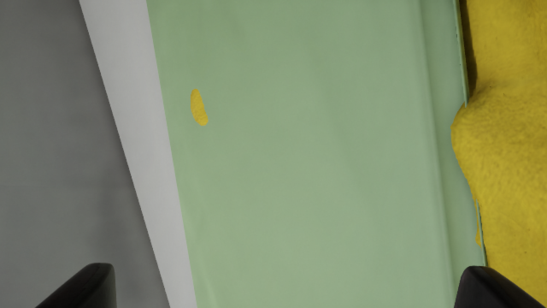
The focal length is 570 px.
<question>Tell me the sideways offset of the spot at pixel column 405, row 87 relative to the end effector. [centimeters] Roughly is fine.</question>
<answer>5cm to the right</answer>
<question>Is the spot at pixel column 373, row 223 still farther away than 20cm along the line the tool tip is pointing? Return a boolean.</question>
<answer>false</answer>
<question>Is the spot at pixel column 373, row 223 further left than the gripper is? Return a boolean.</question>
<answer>false</answer>
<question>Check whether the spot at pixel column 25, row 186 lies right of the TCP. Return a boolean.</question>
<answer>false</answer>
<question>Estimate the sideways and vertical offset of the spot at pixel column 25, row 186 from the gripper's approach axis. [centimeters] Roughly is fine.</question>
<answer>22cm to the left and 14cm down</answer>
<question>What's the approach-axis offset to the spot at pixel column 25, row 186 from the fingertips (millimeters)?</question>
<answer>about 364mm</answer>
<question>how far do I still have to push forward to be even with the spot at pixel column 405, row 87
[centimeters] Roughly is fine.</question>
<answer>about 12cm</answer>
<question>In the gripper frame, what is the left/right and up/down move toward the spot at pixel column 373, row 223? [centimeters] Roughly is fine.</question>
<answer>4cm to the right and 5cm down</answer>
